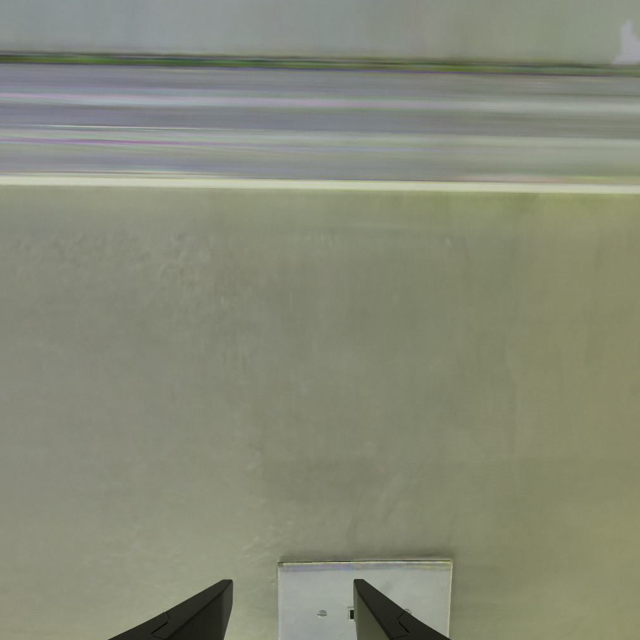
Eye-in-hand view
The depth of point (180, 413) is 22.7 cm.
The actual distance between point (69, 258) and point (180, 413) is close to 12.1 cm.
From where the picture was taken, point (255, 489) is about 23.5 cm away.
